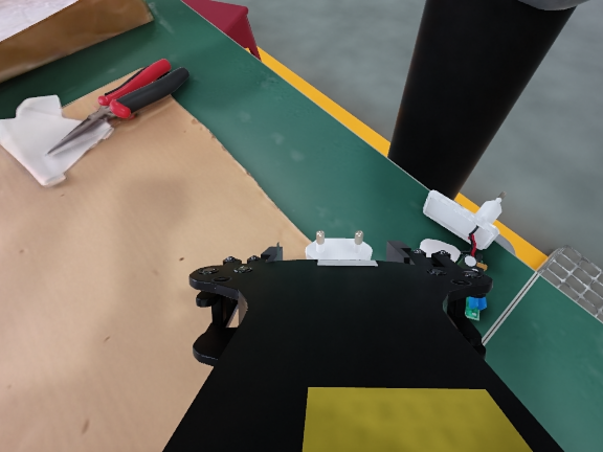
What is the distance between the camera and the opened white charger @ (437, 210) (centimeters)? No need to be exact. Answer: 25 cm.
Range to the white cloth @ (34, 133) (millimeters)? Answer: 333 mm.
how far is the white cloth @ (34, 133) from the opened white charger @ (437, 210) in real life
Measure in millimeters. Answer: 399 mm.
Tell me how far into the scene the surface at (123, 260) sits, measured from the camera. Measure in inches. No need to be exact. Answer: 10 in.
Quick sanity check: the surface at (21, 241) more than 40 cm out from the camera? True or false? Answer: False.
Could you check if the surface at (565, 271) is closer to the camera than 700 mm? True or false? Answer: False.
